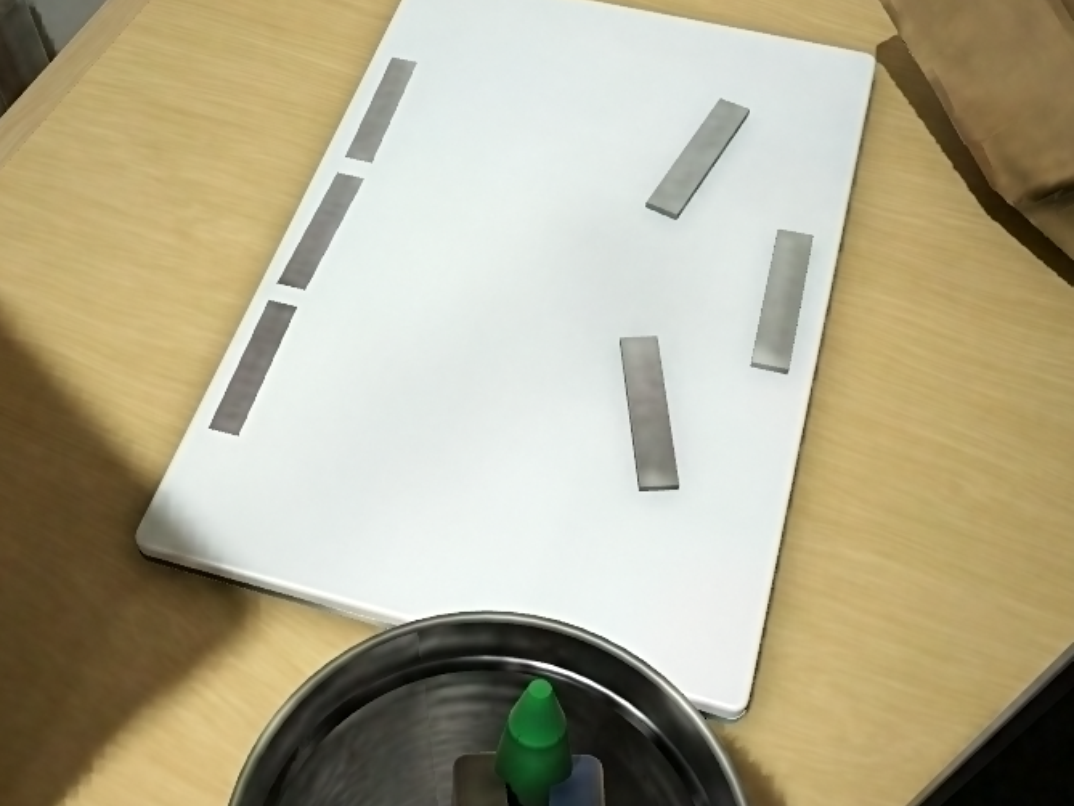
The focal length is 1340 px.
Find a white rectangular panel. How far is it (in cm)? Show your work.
Pixel: (514, 437)
Opposite edges: (281, 244), (810, 392)
Apparent span = sqrt((810 - 281)^2 + (392 - 244)^2) = 549 px
Actual span ≈ 19.8 cm
Depth = focal length * actual span / apparent span = 1340 * 19.8 / 549 = 48.3 cm
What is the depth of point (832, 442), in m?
0.461
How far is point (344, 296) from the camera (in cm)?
48.2
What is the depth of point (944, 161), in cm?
53.3
